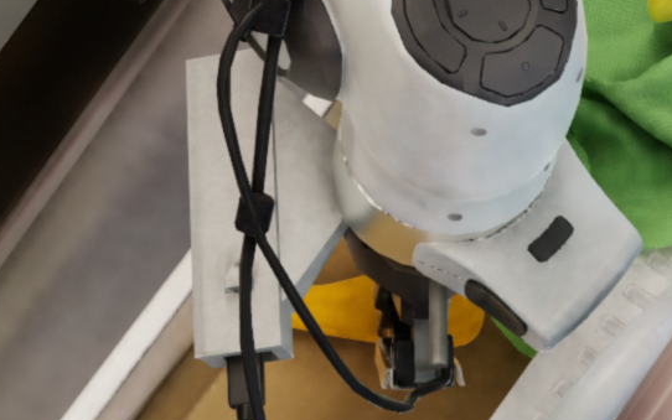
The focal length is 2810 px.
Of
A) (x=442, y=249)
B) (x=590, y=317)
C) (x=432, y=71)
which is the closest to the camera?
(x=432, y=71)

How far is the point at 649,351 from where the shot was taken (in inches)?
40.76

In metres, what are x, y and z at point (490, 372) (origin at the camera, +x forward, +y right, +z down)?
(1.360, 0.075, 0.079)

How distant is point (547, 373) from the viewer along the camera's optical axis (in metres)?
1.257

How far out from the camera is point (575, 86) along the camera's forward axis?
103.2 cm

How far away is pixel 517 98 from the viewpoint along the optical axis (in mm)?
1010

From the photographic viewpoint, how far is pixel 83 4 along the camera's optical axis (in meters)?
1.878

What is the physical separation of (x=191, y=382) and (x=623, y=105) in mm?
250

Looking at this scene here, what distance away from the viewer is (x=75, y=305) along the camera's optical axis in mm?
1869

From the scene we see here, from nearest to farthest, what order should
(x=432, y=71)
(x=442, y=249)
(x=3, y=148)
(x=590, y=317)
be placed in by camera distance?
(x=432, y=71)
(x=442, y=249)
(x=590, y=317)
(x=3, y=148)

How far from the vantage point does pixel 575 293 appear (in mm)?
1132

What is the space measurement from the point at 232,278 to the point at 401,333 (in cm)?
15.8

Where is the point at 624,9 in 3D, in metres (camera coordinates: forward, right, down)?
(1.309, 0.134, -0.094)

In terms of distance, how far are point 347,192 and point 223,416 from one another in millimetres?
237

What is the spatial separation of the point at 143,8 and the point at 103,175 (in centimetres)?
11.7

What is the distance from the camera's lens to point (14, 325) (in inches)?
73.43

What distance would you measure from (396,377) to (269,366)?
0.129 metres

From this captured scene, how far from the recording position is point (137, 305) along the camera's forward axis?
1868mm

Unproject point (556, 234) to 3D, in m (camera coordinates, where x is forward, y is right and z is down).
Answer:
(1.131, 0.089, 0.010)

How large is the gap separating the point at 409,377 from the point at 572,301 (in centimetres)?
12.3

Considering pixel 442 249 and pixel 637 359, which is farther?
pixel 442 249

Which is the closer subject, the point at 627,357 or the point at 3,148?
the point at 627,357
